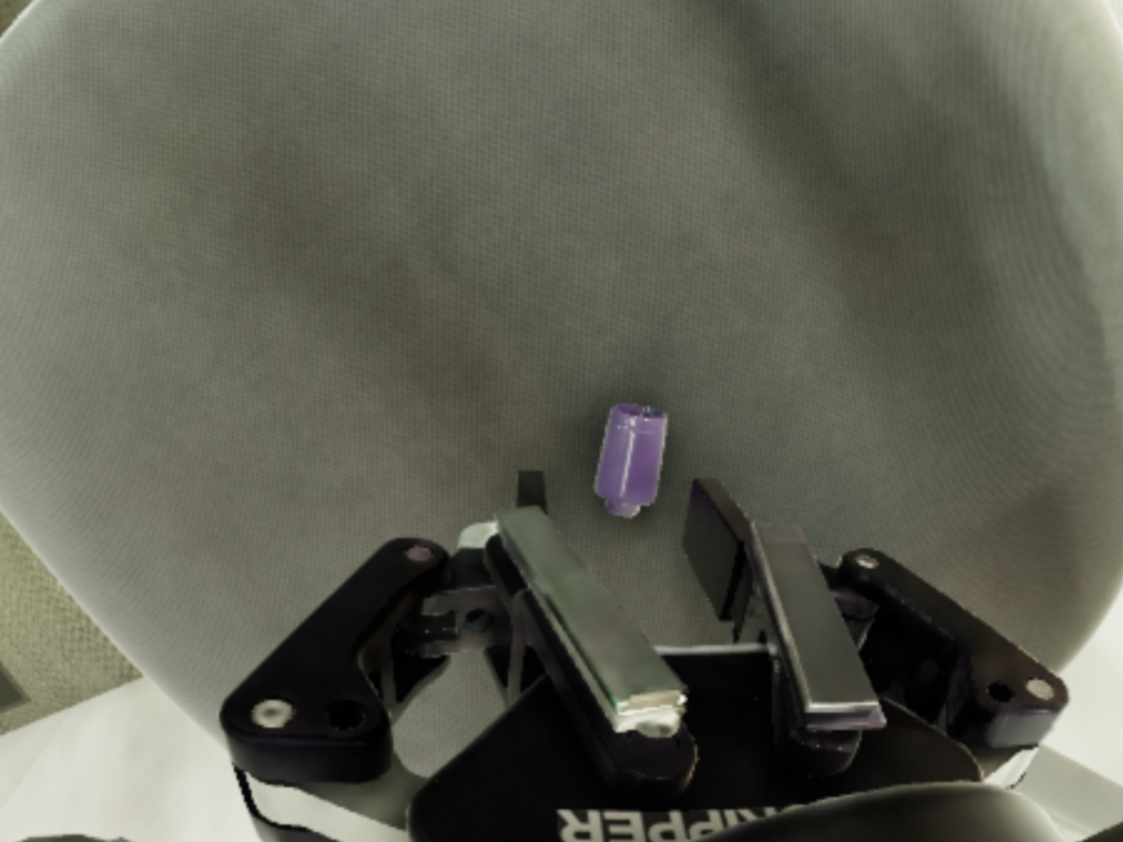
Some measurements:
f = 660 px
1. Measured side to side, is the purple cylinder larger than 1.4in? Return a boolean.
False
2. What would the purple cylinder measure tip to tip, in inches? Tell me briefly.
1.2in or so.
